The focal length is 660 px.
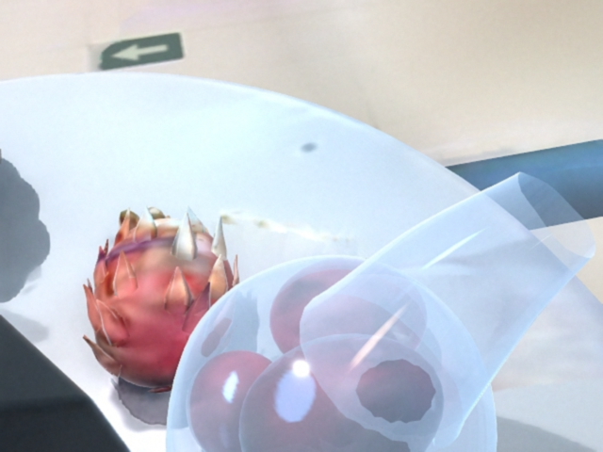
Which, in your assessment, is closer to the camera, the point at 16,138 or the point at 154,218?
the point at 154,218

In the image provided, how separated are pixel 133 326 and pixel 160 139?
27.0 centimetres

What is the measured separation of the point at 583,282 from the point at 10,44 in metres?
1.86

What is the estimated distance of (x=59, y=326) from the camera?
519mm

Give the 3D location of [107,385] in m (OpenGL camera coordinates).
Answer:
(-0.143, -0.118, -0.485)

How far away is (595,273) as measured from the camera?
1493mm

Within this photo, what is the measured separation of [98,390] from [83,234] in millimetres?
154

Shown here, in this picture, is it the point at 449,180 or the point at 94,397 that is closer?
the point at 94,397

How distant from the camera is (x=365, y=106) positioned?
1.89 m

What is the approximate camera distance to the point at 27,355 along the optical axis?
0.12 metres

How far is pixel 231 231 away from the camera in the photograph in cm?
57.5

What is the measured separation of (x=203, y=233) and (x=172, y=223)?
0.94 inches

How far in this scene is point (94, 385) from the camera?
1.591 feet

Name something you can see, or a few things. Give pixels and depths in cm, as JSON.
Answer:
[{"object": "dragon fruit", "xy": [167, 298], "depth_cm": 43.5}]

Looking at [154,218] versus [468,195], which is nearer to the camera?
[154,218]

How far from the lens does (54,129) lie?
0.67 meters

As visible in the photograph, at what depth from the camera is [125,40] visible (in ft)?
7.02

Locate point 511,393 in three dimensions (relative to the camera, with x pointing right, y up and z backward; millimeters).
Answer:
(150, -119, -470)
